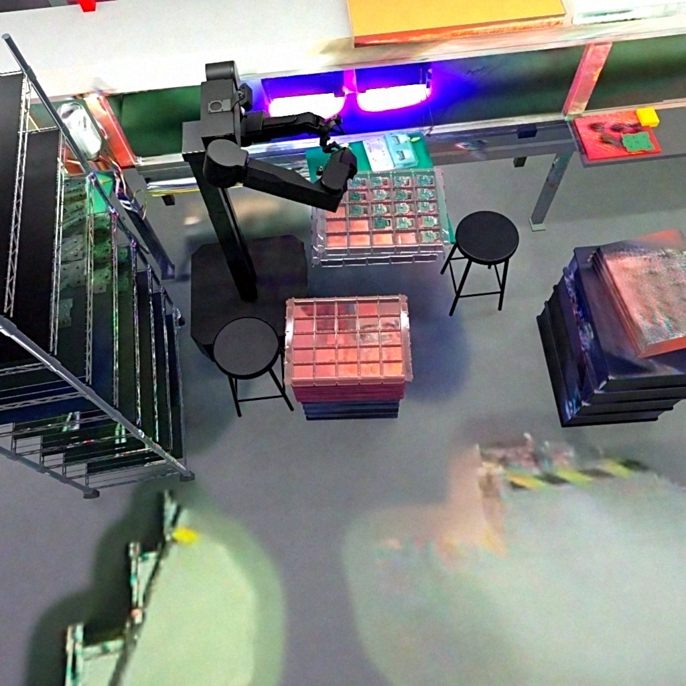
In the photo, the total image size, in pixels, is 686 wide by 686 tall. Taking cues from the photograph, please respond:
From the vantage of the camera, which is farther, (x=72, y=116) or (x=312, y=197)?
(x=72, y=116)

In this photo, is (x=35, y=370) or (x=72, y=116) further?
(x=72, y=116)

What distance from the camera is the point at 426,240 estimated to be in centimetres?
228.7

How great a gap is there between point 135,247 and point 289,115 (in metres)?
0.870

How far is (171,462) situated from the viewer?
8.207 feet

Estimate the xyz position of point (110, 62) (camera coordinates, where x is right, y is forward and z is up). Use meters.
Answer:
(-0.922, 2.297, 1.111)

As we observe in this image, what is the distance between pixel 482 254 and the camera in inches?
106.80

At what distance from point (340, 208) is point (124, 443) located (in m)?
1.381

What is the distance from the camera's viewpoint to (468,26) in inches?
88.11

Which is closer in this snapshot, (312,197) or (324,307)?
(312,197)

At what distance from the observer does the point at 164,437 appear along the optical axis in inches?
100.21

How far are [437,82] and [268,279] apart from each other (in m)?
1.254

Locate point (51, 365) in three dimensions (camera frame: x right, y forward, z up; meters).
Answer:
(-0.775, 1.540, -0.060)

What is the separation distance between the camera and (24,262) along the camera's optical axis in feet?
5.539

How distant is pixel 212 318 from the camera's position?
2926 mm

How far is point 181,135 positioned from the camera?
104.83 inches

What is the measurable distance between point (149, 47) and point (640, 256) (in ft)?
7.074
